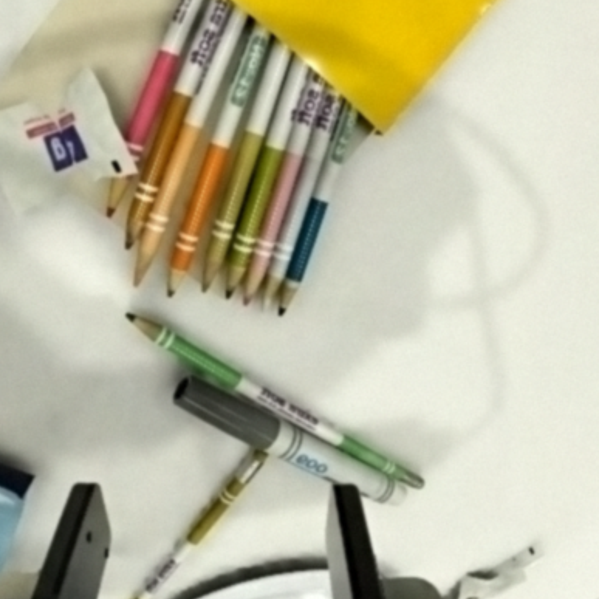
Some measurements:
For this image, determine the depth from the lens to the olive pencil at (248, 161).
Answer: 0.170 m
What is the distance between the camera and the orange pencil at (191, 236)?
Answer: 0.174 m
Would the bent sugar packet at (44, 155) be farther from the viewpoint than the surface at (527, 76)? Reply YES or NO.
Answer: NO
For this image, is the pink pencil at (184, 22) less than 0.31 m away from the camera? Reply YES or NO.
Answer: YES
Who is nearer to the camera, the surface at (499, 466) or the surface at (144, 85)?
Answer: the surface at (144, 85)
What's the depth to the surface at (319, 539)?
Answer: 0.263 m
